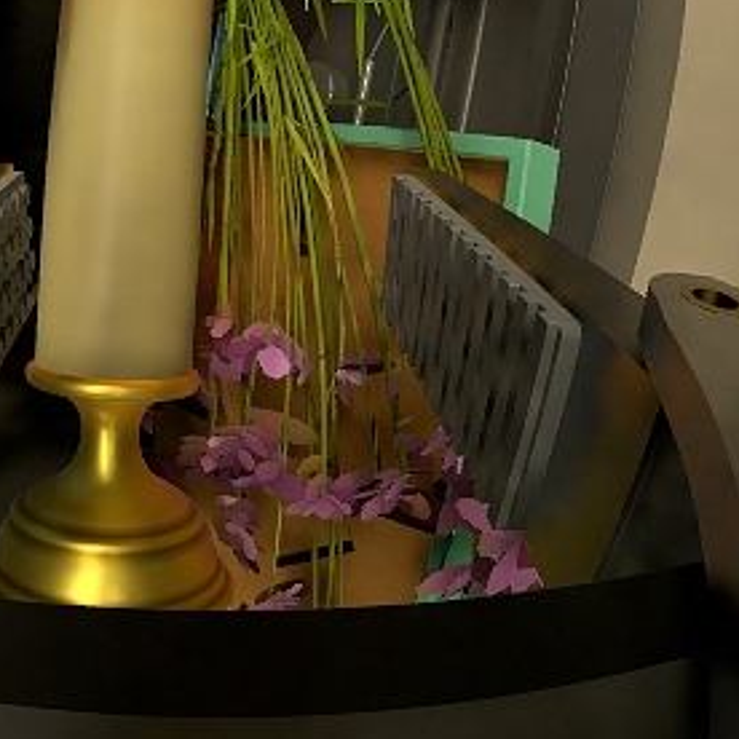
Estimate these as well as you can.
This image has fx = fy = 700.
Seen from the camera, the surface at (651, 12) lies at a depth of 212 millimeters.
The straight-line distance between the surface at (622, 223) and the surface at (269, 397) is 142 millimeters.
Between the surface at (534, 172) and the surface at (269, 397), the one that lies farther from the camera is the surface at (269, 397).
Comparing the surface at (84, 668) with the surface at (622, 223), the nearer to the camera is the surface at (84, 668).
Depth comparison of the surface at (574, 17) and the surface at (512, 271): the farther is the surface at (574, 17).
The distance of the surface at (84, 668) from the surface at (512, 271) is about 54 millimeters.
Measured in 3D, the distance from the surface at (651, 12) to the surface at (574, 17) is 30 millimeters.
